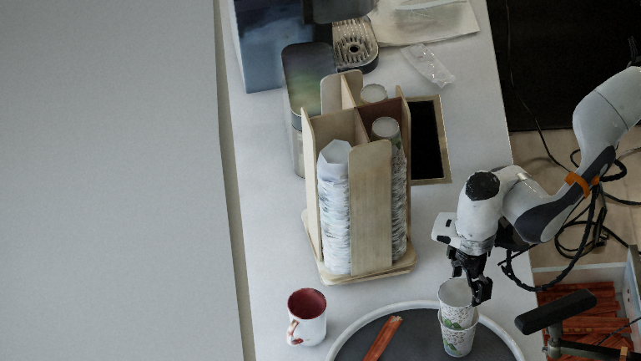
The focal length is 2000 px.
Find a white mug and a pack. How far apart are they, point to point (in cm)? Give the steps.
White mug: at (301, 315), depth ≈ 446.7 cm
Pack: at (601, 320), depth ≈ 462.6 cm
Gap in the image plane ≈ 69.3 cm
Depth gap = 462.6 - 446.7 = 15.9 cm
Total distance = √(gap in the image plane² + depth gap²) = √(69.3² + 15.9²) = 71.1 cm
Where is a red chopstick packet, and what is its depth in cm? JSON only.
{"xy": [385, 333], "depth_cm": 442.2}
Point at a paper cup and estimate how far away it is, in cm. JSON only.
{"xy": [455, 347], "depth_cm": 434.3}
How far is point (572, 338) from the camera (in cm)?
459.4
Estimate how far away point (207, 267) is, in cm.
278.3
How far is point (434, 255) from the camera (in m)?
4.596
